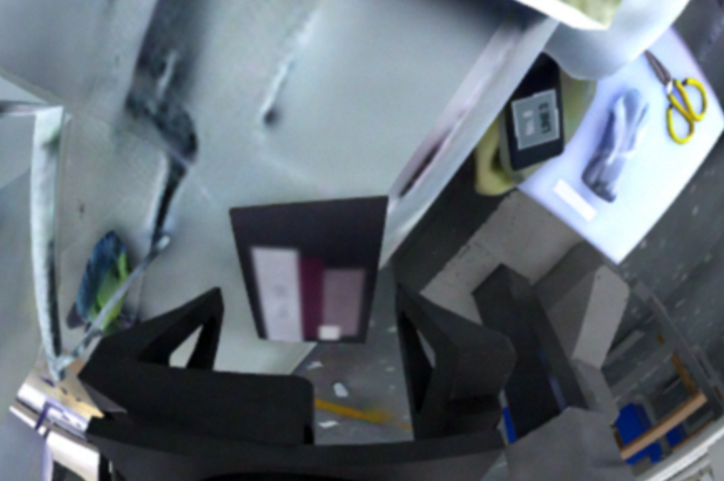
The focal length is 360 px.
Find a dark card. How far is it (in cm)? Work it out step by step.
Position in the image: (317, 271)
Opposite edges: (241, 269), (378, 269)
Apparent span = 378 - 241 = 137 px
Physical span ≈ 6.8 cm
Depth = focal length × physical span / apparent span = 360 × 6.8 / 137 = 17.9 cm
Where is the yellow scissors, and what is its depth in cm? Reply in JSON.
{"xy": [661, 77], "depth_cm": 31.8}
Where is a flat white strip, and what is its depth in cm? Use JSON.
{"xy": [577, 198], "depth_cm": 43.1}
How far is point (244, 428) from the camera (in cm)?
7.5
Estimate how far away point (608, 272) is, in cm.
70.4
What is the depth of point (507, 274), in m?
0.803
